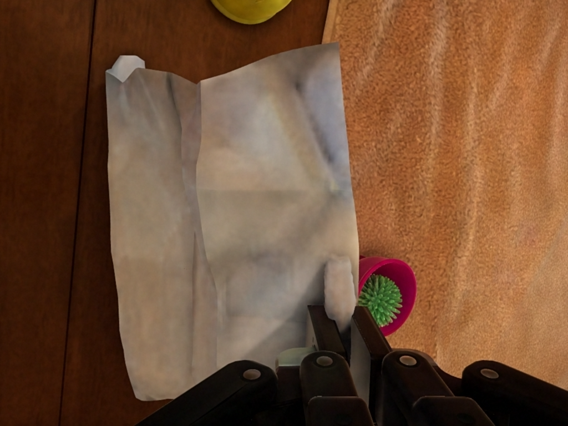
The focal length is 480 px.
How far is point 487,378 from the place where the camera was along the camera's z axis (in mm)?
113

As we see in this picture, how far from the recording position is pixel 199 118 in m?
0.146

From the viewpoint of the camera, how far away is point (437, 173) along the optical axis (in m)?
0.395

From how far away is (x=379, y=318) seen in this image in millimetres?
343

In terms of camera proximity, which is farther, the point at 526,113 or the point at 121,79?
the point at 526,113

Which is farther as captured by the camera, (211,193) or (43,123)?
(43,123)

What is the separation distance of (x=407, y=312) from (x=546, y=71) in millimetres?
277

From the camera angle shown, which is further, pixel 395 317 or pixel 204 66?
pixel 395 317

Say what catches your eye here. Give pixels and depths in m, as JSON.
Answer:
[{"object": "crumpled white sheet", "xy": [219, 208], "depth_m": 0.147}]

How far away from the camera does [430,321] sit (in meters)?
0.425

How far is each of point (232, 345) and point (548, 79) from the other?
1.417ft

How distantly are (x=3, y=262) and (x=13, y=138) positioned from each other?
0.064 m

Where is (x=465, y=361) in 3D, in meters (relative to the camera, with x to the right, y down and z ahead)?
(0.183, 0.149, 0.477)

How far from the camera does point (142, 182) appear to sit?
21.5cm

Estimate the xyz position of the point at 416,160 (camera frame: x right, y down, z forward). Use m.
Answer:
(0.105, -0.041, 0.376)

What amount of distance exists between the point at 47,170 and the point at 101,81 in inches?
2.15

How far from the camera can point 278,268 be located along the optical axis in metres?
0.161

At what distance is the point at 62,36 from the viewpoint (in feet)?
0.784
